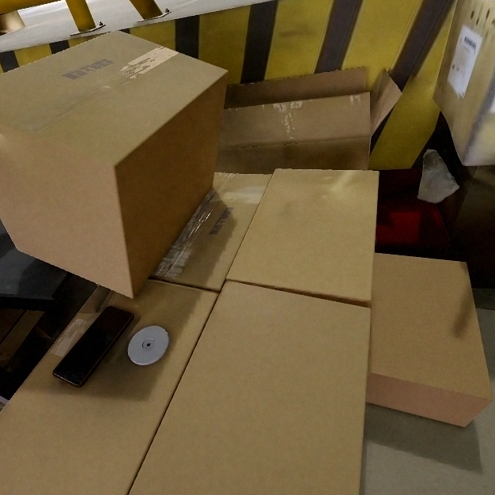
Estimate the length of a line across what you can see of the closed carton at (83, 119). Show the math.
Actual span ≈ 53.5 cm
Edges: (27, 253), (120, 31)
Apparent span = √((120 − 27)² + (253 − 31)²) = 241 px
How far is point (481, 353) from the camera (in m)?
0.791
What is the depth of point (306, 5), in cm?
112.8
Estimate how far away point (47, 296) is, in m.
0.644
